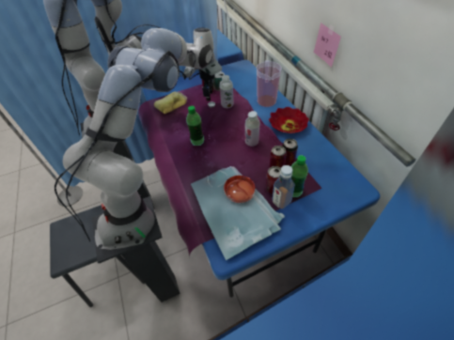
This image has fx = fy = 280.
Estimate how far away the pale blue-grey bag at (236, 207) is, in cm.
112.5
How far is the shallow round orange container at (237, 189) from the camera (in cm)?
111.1
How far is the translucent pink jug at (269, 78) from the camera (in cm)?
143.1
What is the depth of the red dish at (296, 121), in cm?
136.3
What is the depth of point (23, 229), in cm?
192.0
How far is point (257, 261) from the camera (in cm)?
98.4
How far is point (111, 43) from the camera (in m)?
1.283
